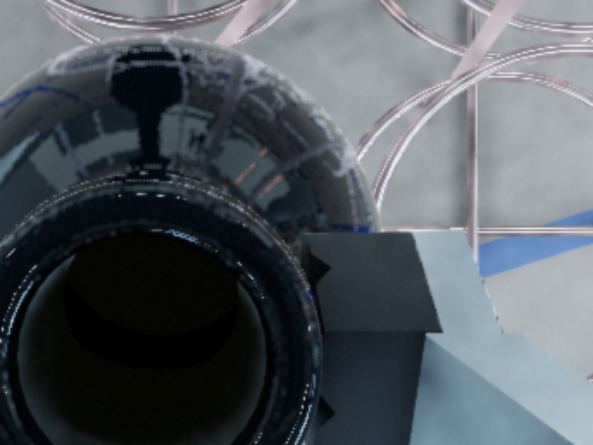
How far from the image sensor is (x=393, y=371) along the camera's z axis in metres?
0.099

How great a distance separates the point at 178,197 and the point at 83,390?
3.8 cm

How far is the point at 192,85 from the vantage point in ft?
0.527

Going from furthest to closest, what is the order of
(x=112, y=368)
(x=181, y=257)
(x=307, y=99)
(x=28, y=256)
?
1. (x=181, y=257)
2. (x=112, y=368)
3. (x=307, y=99)
4. (x=28, y=256)

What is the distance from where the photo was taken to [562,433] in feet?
0.283

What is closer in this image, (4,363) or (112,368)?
(4,363)

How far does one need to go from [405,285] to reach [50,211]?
0.033 metres

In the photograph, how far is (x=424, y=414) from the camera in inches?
3.92

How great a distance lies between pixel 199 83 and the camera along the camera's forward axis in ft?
0.530

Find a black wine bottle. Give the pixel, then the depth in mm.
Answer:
(137,195), 84 mm

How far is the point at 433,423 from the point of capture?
9.9 centimetres

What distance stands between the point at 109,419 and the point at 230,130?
0.186 feet

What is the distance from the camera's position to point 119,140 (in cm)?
15.2

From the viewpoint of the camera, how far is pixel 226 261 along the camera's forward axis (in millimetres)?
85

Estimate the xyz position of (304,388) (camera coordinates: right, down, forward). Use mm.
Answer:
(0, 12, 86)

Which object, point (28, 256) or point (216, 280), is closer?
point (28, 256)

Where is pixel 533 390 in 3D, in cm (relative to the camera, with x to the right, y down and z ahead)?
(1.7, 1.2, 9.0)

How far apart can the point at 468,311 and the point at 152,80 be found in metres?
0.075
